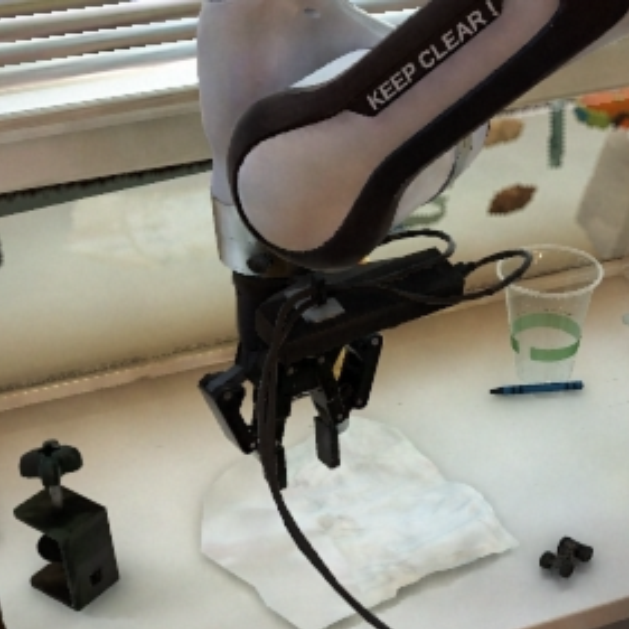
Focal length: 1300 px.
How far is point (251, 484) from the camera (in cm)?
108.5
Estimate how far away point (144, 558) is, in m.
1.021
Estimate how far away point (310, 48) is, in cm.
75.2
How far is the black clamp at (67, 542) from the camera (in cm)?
99.8
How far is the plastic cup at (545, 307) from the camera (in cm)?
119.9
